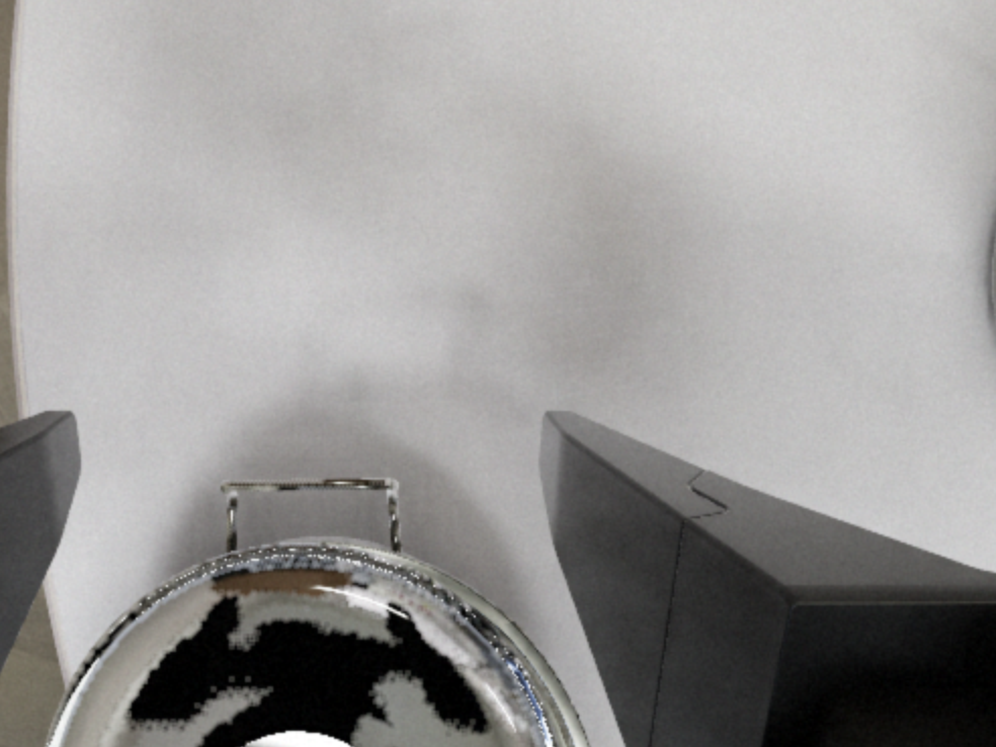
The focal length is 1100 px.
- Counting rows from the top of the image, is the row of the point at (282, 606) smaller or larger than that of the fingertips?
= Larger
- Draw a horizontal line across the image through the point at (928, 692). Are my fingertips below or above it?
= Above
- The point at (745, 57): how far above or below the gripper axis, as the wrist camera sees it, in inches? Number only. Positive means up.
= +1.3
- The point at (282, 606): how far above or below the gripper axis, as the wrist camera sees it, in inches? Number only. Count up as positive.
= -1.7
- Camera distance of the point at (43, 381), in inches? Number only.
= 9.2
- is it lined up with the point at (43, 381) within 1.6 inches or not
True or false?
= False
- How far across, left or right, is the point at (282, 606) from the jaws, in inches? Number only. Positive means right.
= -0.2
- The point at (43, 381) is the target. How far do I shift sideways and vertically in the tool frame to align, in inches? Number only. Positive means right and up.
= -2.4, -1.2
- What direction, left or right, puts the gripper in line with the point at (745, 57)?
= right
